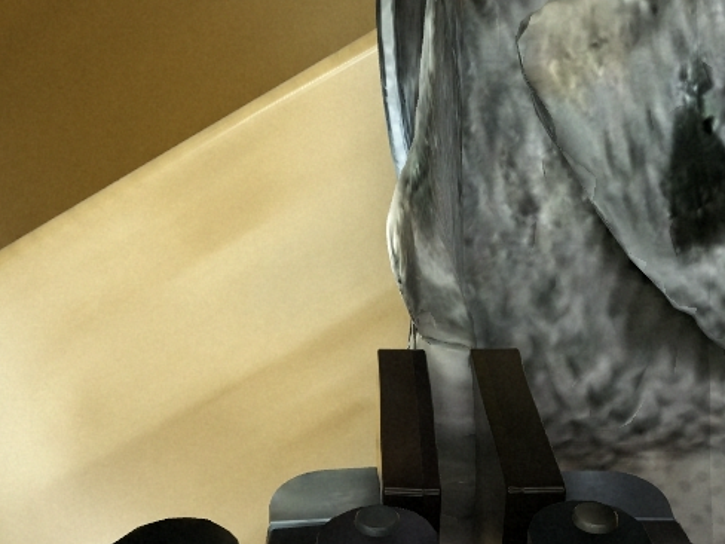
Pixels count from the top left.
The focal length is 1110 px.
Seen from the camera, the point at <216, 358> lies at a depth of 0.246 meters.
Relative to the camera, the point at <129, 134> sits at a depth of 0.593 meters.
The point at <505, 45> has a depth from the camera of 0.217 meters.
The scene depth at the point at <231, 321> is 0.246 meters.
In this image, the depth of the point at <164, 424> is roughly 0.247 meters.
The point at <164, 424> and the point at <505, 45> are 0.110 meters apart.
In camera coordinates, the point at <556, 118> has a depth of 0.217 meters.
